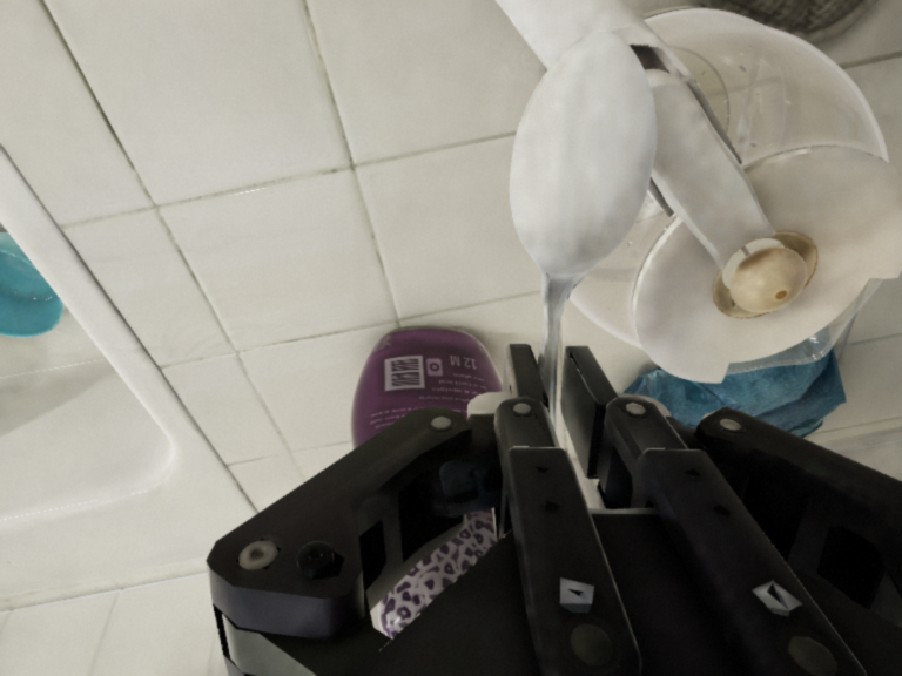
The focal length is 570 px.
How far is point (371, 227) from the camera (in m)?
0.342
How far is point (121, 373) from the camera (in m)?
0.395
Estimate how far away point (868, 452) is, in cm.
53.2
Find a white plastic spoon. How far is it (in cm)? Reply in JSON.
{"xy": [592, 116], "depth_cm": 11.7}
